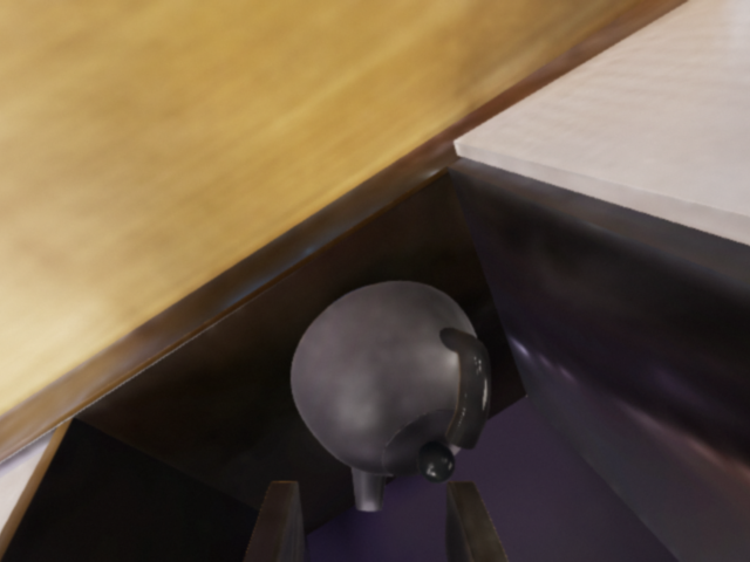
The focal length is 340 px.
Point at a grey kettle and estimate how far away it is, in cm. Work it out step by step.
Pixel: (415, 355)
Endpoints: (311, 433), (475, 334)
Size in pixels = sqrt((475 - 311)^2 + (433 - 334)^2) = 192 px
True size ≈ 10.6 cm
Distance = focal length * true size / size in pixels = 340 * 10.6 / 192 = 18.8 cm
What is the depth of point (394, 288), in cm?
19.8
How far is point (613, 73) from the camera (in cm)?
18.2
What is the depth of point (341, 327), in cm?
18.6
